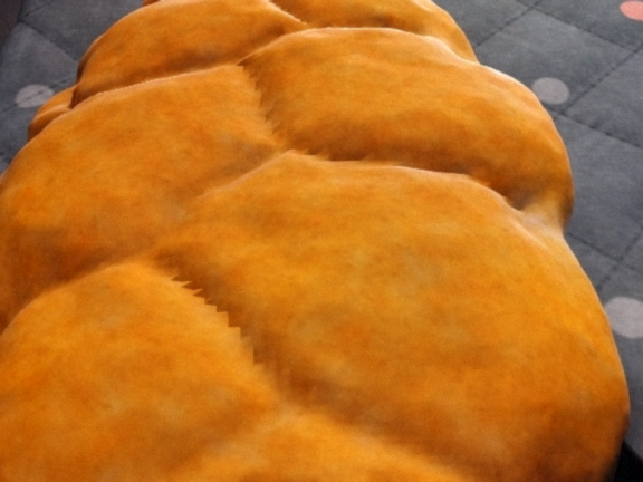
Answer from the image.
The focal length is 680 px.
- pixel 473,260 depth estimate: 0.072 metres
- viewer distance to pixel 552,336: 0.067 metres
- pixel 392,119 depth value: 0.088 metres
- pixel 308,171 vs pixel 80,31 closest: pixel 308,171
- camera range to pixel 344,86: 0.094 metres
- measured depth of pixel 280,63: 0.099 metres
